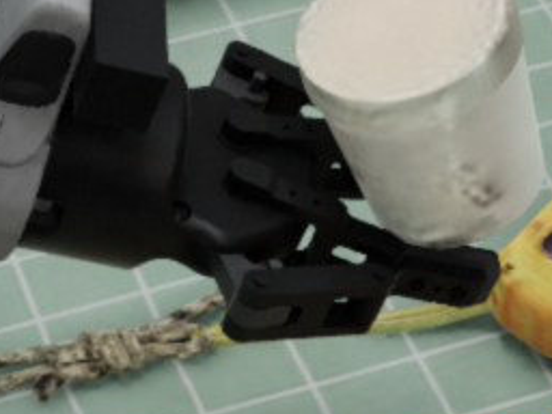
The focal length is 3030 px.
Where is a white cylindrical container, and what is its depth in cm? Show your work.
Pixel: (453, 192)
Opposite edges: (362, 193), (538, 130)
Size in the image = √((538 - 362)² + (193 - 130)²) = 187 px
Physical size ≈ 6.5 cm
Distance = focal length × physical size / size in the image = 3030 × 6.5 / 187 = 105.3 cm
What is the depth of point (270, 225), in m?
1.057
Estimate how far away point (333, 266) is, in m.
1.050
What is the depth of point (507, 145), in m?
1.042
